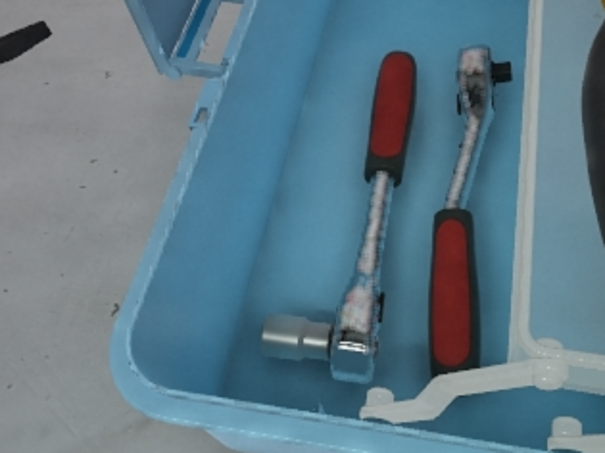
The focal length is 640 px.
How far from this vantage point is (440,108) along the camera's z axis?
0.281 meters

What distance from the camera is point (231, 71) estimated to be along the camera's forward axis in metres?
0.211

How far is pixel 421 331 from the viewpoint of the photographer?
229mm

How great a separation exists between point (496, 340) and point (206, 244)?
106mm

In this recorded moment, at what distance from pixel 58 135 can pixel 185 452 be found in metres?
0.160

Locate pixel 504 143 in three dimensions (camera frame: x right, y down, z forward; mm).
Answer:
(87, -36, 267)

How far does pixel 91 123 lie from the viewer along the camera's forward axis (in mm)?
306

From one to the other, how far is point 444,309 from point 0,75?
0.818 ft

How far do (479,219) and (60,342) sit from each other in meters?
0.166

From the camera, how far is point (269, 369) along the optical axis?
23.0cm

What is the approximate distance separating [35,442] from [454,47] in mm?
238

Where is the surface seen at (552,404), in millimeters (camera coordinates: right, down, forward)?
(84, 59, 209)

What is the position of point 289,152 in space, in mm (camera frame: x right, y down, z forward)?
(-4, -32, 277)

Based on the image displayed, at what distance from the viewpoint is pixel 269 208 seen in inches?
10.28

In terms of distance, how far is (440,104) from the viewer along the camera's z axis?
28.2 centimetres

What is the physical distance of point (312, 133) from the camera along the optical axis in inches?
11.14

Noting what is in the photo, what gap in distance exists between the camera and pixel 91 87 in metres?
0.318
